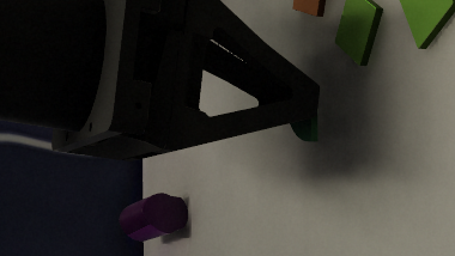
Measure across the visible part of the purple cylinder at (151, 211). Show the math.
Physical size ≈ 2.6 cm
Edges: (147, 197), (160, 235)
Apparent size = √((160 - 147)² + (235 - 197)²) = 40 px
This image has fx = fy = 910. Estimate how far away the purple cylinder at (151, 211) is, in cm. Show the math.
Distance = focal length · physical size / apparent size = 910 · 2.6 / 40 = 59.1 cm
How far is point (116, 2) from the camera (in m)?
0.34
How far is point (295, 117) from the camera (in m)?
0.39
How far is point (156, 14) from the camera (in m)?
0.35
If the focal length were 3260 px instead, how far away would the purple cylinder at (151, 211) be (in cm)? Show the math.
Distance = focal length · physical size / apparent size = 3260 · 2.6 / 40 = 211.9 cm
